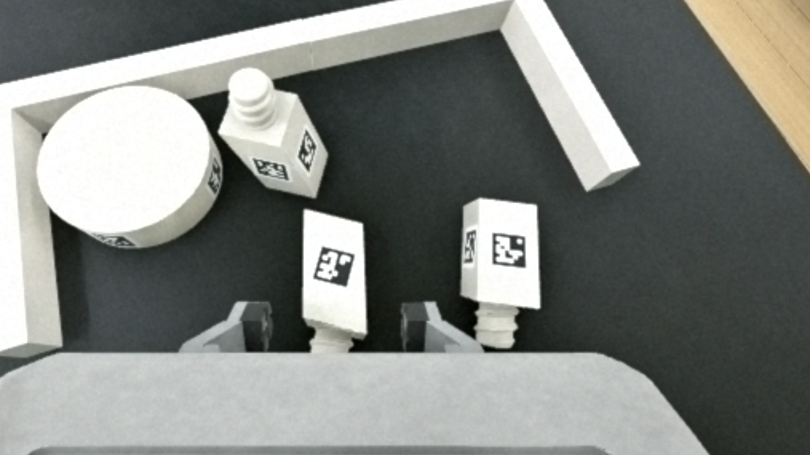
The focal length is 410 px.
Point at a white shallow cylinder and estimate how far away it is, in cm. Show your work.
Pixel: (144, 170)
Opposite edges: (52, 210), (205, 128)
Size in the image = √((205 - 52)² + (210 - 128)²) = 174 px
Actual size ≈ 9.7 cm
Distance from the camera = focal length × actual size / size in the image = 410 × 9.7 / 174 = 22.9 cm
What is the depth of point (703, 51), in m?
0.33
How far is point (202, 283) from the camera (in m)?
0.25
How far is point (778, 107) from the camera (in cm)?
123.6
